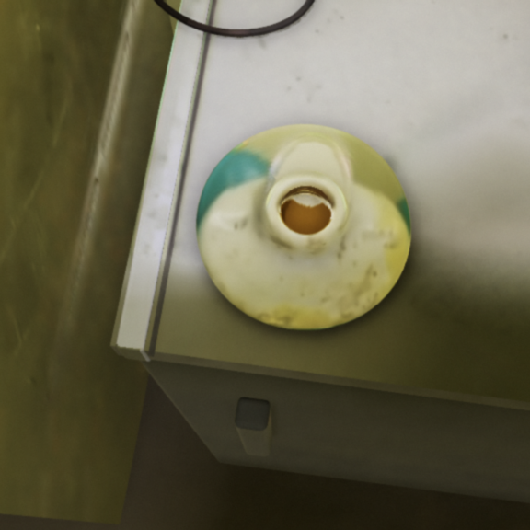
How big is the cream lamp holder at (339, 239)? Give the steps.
Physical size: about 11.3 cm
Opposite edges: (196, 227), (411, 227)
Apparent size = 411 - 196 = 215 px
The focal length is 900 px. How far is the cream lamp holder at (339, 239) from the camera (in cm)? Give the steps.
Distance = focal length * physical size / apparent size = 900 * 11.3 / 215 = 47.3 cm
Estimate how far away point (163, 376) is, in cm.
54.7
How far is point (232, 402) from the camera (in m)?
0.618
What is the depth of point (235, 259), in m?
0.465
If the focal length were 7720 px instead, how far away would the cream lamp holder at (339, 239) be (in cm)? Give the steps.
Distance = focal length * physical size / apparent size = 7720 * 11.3 / 215 = 405.7 cm
